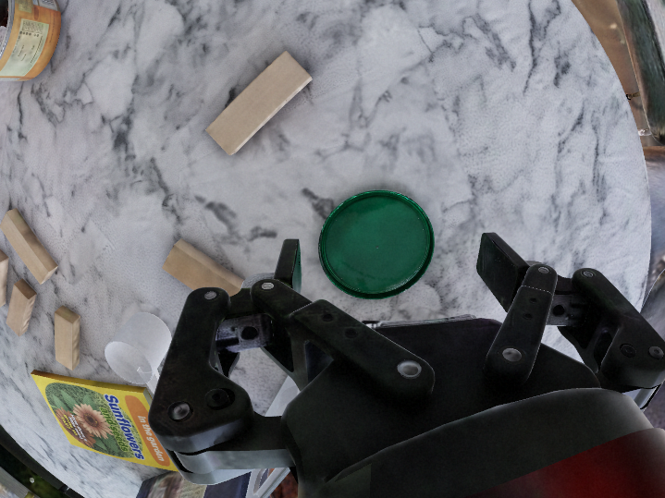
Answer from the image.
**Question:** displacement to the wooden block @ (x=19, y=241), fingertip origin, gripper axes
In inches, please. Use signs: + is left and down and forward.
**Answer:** +12.7, +1.5, +2.7

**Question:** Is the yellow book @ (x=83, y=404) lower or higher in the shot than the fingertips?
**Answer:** lower

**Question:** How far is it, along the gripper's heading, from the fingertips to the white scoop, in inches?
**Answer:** 2.3

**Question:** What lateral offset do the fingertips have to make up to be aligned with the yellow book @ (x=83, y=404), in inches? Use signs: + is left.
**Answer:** +12.8

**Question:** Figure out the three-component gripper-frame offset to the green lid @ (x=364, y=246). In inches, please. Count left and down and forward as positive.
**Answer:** +0.1, +1.6, +3.0

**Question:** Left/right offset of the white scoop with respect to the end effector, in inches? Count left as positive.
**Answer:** +8.3

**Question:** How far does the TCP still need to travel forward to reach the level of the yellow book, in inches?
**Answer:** 2.2

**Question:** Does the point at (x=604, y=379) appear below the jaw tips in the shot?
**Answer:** yes

